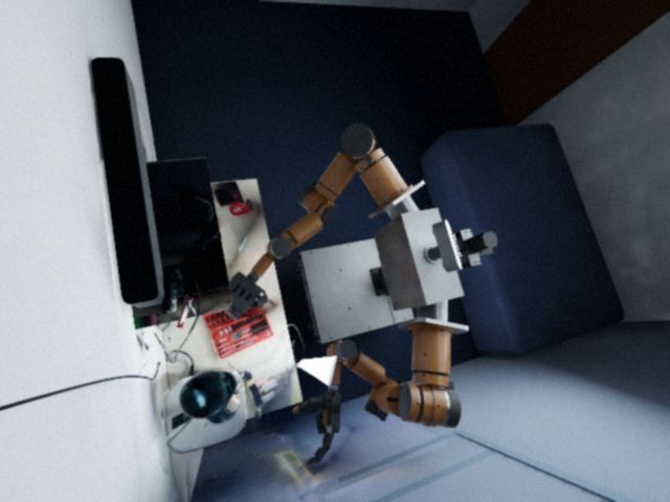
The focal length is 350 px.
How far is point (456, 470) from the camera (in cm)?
112.9
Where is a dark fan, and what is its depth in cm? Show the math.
Pixel: (202, 404)
Edges: (199, 372), (205, 418)
Size in pixels = √((205 - 199)² + (418 - 372)²) = 46 px
True size ≈ 13.9 cm
Distance from the camera = focal length · true size / size in pixels = 350 · 13.9 / 46 = 105.8 cm
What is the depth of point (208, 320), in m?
1.476
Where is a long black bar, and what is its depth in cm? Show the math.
Pixel: (144, 252)
Edges: (106, 184), (148, 178)
Size in pixels = √((148 - 106)² + (184 - 178)²) = 42 px
True size ≈ 12.9 cm
Distance from the camera = focal length · true size / size in pixels = 350 · 12.9 / 42 = 107.5 cm
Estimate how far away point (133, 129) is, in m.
1.052
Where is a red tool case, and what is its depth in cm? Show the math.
Pixel: (214, 332)
Edges: (210, 338), (266, 317)
Size in pixels = √((266 - 210)² + (338 - 317)²) = 60 px
True size ≈ 24.5 cm
Distance from the camera = focal length · true size / size in pixels = 350 · 24.5 / 60 = 142.9 cm
